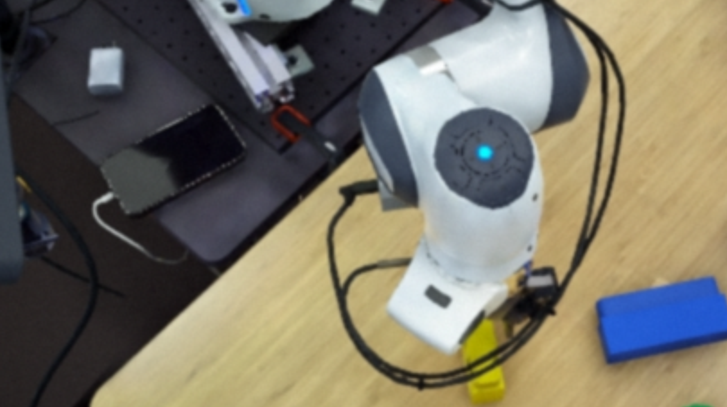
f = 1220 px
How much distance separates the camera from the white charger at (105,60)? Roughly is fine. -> 5 feet
